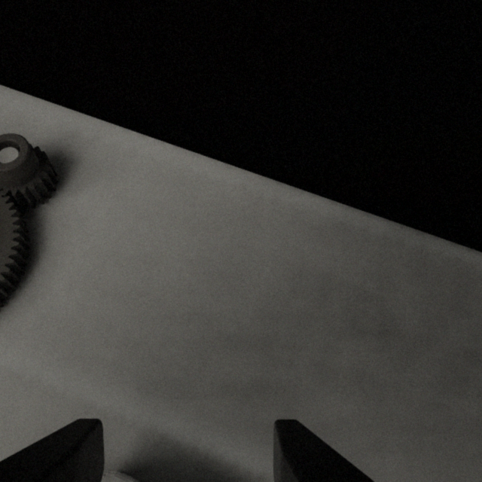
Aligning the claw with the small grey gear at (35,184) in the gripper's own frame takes 0.062 metres left and 0.044 metres up.
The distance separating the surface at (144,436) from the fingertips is 0.064 metres.
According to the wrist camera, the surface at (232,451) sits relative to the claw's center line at 0.033 metres down.
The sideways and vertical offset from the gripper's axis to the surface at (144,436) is 0.019 metres left and 0.029 metres down.
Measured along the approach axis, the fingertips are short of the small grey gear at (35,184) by 0.095 metres.
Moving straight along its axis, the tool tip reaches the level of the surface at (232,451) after 0.052 metres.
